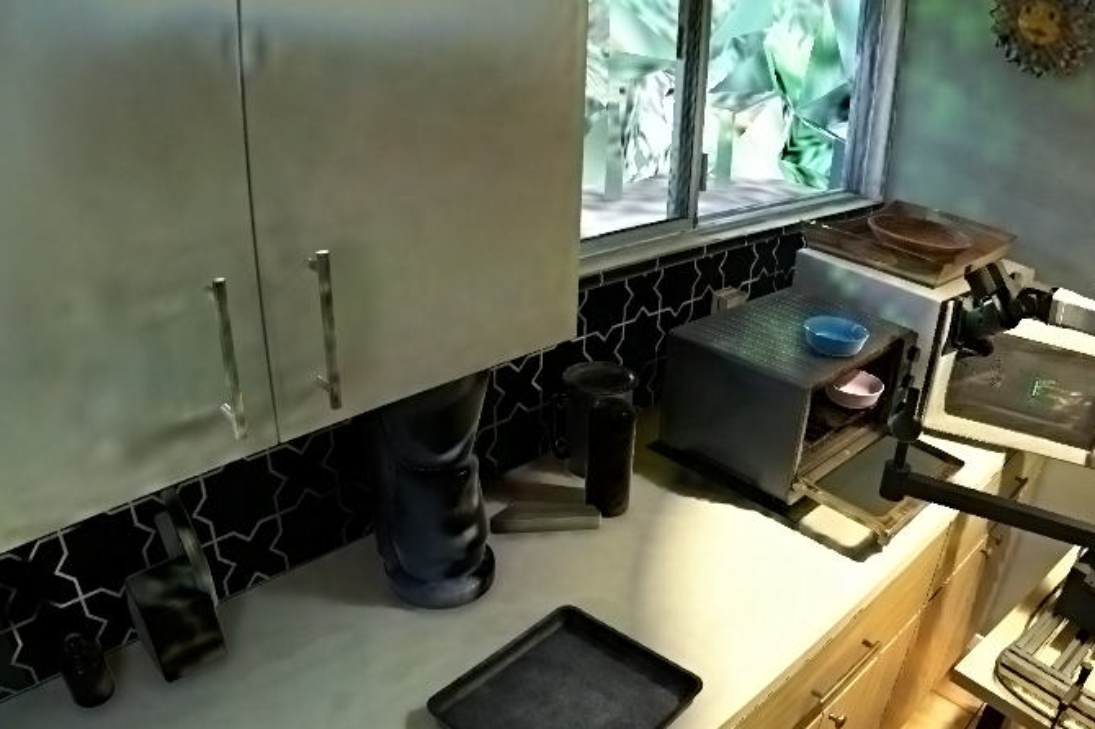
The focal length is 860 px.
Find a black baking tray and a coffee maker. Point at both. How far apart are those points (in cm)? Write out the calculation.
Black baking tray: at (527, 700), depth ≈ 107.9 cm
Coffee maker: at (442, 510), depth ≈ 116.3 cm
Difference in the image plane ≈ 26.8 cm
Depth difference = 116.3 − 107.9 = 8.4 cm
Distance = √(difference in the image plane² + depth difference²) = √(26.8² + 8.4²) = 28.1 cm
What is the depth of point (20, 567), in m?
0.960
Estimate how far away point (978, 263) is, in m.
1.776
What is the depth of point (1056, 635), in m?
1.392
